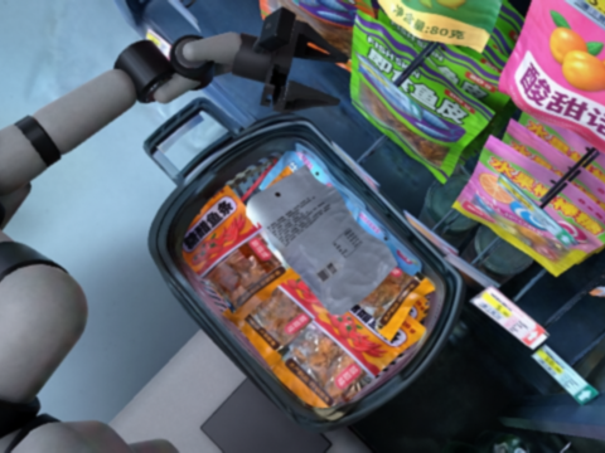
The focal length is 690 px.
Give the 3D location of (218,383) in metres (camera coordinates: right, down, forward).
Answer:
(-0.158, 0.296, 1.308)

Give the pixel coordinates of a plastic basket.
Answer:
(308, 137)

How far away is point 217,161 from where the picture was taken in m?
1.191

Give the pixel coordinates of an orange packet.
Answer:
(393, 300)

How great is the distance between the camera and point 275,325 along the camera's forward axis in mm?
1161

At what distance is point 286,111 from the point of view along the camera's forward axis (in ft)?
3.060

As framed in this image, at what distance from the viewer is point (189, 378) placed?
1.314 m

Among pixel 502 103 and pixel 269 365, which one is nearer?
pixel 502 103

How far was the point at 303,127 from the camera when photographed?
1.198 m

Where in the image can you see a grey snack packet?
(299, 233)

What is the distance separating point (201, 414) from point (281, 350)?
0.858ft

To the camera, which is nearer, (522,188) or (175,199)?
(522,188)

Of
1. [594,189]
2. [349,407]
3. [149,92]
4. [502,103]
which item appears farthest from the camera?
[349,407]

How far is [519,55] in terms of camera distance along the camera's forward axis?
0.610 meters

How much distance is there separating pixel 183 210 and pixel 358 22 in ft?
1.694

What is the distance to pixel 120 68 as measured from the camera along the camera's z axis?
0.869m

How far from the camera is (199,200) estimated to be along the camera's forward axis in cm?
121.1

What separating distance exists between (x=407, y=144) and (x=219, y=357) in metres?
0.580

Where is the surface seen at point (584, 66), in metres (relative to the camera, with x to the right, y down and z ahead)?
(0.222, -0.127, 0.545)

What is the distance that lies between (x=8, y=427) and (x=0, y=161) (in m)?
0.349
